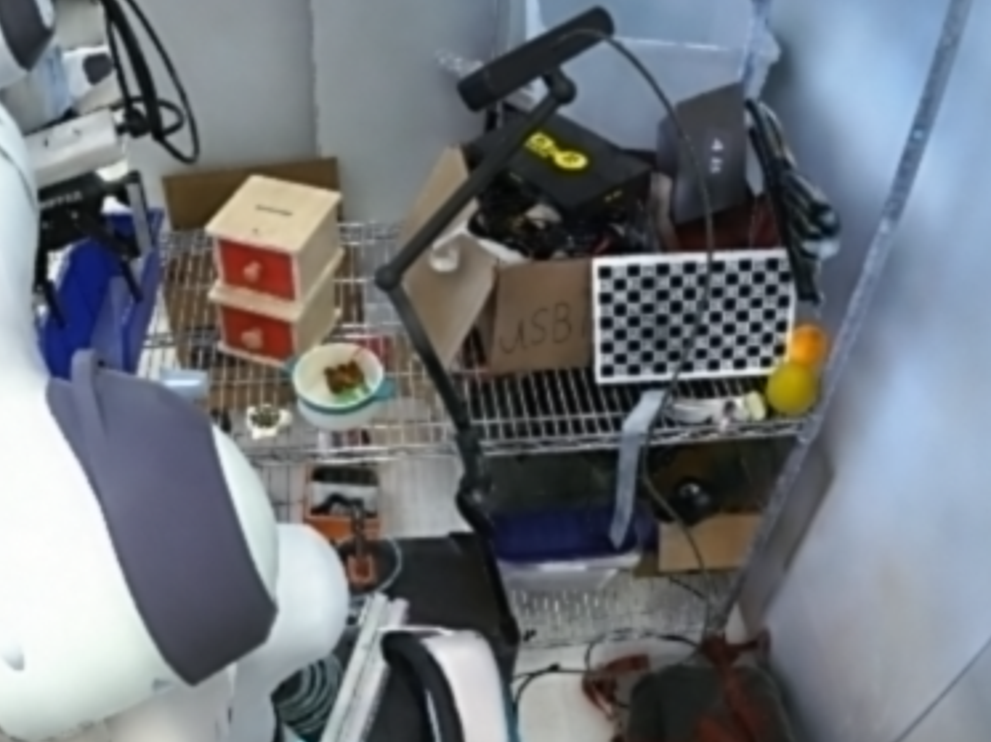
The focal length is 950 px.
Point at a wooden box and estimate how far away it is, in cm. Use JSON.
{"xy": [285, 219], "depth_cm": 131.4}
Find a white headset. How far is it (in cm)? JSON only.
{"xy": [442, 663], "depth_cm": 86.5}
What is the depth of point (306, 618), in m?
0.595
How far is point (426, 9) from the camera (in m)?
2.042
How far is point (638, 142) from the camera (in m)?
1.712
